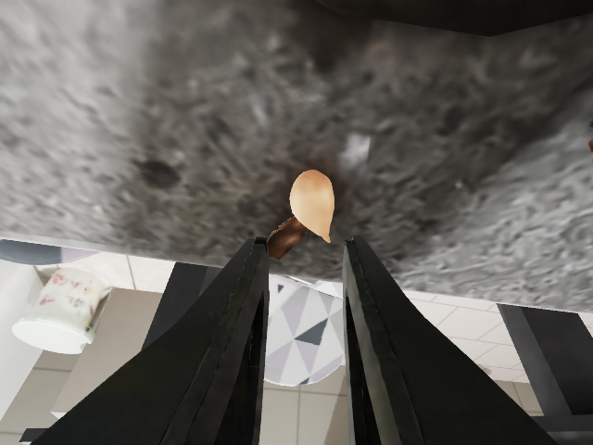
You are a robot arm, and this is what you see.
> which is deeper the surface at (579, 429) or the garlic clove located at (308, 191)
The surface at (579, 429).
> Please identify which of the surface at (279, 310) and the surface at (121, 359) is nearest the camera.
The surface at (279, 310).
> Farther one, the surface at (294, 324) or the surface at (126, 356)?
The surface at (126, 356).
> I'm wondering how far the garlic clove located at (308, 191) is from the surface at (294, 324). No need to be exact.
67 cm.
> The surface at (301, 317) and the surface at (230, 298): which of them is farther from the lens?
The surface at (301, 317).
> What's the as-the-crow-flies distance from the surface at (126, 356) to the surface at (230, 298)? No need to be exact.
162 cm.
